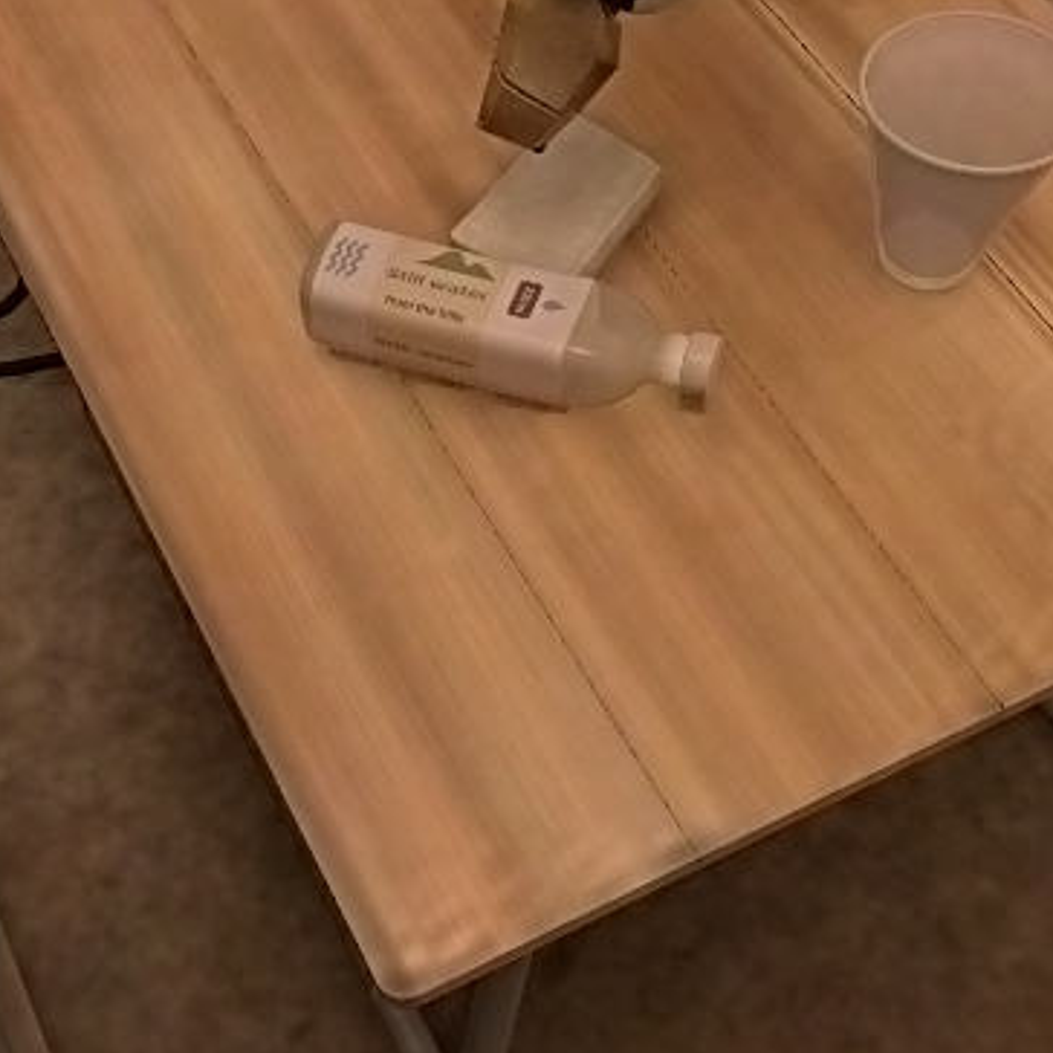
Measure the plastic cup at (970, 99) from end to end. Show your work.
Physical span ≈ 11.9 cm
Opposite edges: (873, 214), (1036, 23)
Span in the image = √((1036 − 873)² + (214 − 23)²) = 251 px
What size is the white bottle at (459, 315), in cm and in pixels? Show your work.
Physical span ≈ 19.4 cm
Opposite edges: (301, 278), (681, 367)
Span in the image = √((681 − 301)² + (367 − 278)²) = 390 px
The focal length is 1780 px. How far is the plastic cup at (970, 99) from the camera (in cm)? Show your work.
Depth = focal length × physical span / span in the image = 1780 × 11.9 / 251 = 84.4 cm
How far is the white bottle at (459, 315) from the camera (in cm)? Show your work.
Depth = focal length × physical span / span in the image = 1780 × 19.4 / 390 = 88.5 cm
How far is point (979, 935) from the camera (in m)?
1.205
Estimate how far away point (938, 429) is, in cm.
88.7
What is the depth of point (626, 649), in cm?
82.3
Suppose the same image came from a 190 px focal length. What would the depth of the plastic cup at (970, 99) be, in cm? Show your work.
Depth = focal length × physical span / span in the image = 190 × 11.9 / 251 = 9.0 cm
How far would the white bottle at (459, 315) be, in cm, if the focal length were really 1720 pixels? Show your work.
Depth = focal length × physical span / span in the image = 1720 × 19.4 / 390 = 85.6 cm
